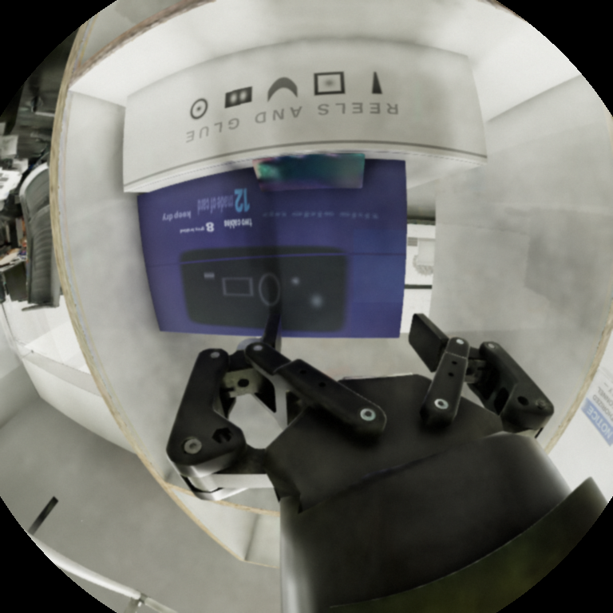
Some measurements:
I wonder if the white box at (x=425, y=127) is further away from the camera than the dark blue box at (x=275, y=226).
no

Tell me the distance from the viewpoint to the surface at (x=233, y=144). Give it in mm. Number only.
100

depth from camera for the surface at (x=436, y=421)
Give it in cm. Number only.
6.3

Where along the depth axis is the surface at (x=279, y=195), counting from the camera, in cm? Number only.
12.7

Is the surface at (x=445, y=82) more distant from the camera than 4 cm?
yes

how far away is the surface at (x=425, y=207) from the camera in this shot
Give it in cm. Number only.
101.5

